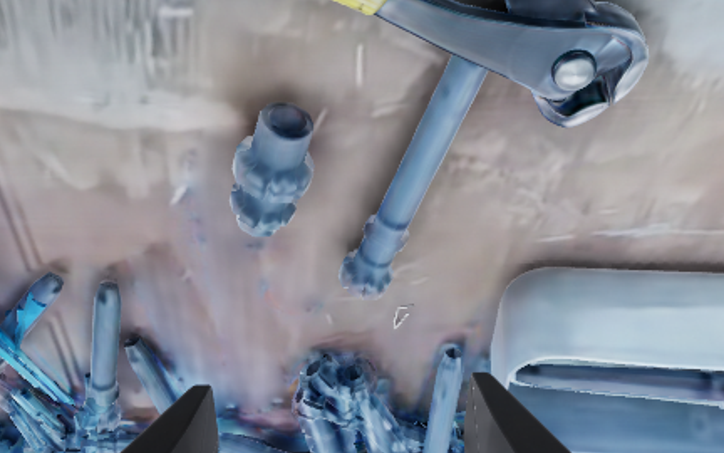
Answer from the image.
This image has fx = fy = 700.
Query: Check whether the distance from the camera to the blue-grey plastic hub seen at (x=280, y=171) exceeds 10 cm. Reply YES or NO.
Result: YES
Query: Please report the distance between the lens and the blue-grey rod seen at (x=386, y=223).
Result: about 21.8 cm
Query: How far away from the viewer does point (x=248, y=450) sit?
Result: about 31.5 cm
